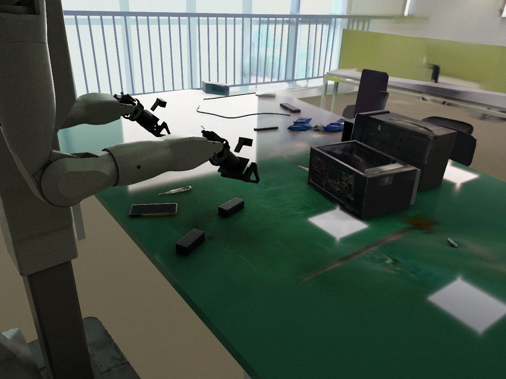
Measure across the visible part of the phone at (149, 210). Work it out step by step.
Physical size: about 16.9 cm
Endpoints: (129, 211), (177, 209)
Apparent size = sqrt((177 - 129)^2 + (211 - 209)^2) = 48 px
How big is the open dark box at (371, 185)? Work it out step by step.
Physical size: about 45.0 cm
Endpoints: (309, 157), (412, 204)
Apparent size = sqrt((412 - 309)^2 + (204 - 157)^2) = 113 px
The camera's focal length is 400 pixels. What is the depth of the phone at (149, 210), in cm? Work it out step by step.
Distance = focal length * physical size / apparent size = 400 * 16.9 / 48 = 140.8 cm
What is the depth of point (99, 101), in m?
1.388
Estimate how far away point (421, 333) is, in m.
0.991
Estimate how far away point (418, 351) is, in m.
0.937
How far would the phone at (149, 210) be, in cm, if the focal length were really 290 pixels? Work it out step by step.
Distance = focal length * physical size / apparent size = 290 * 16.9 / 48 = 102.1 cm
